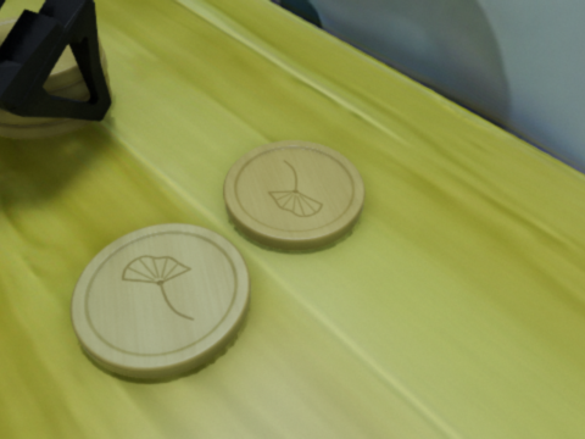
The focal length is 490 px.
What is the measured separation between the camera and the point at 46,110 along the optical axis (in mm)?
246

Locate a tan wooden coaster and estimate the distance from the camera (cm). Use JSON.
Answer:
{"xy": [328, 205], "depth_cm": 25.7}

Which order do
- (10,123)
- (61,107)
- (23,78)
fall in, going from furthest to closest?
(10,123) > (61,107) > (23,78)

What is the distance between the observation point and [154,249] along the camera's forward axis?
0.236m

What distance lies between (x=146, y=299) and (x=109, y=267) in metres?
0.026

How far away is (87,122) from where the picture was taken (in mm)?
299

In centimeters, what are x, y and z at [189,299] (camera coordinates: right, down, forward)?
(-4.5, 3.5, 21.9)

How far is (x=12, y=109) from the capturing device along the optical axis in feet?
0.741

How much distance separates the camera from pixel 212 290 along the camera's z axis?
0.222 meters

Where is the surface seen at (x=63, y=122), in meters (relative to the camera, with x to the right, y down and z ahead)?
(-0.130, -0.055, 0.289)

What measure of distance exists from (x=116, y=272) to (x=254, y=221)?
0.068 m

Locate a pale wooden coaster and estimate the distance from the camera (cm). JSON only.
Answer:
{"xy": [190, 305], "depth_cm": 21.7}

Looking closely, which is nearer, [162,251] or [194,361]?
[194,361]

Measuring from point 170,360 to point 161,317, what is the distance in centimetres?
2.1

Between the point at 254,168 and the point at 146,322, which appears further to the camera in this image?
the point at 254,168

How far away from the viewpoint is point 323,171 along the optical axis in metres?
0.274

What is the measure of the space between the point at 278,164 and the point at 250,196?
0.030 metres

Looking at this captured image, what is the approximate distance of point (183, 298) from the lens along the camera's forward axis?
0.718 ft

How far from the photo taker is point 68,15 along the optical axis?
23.6cm
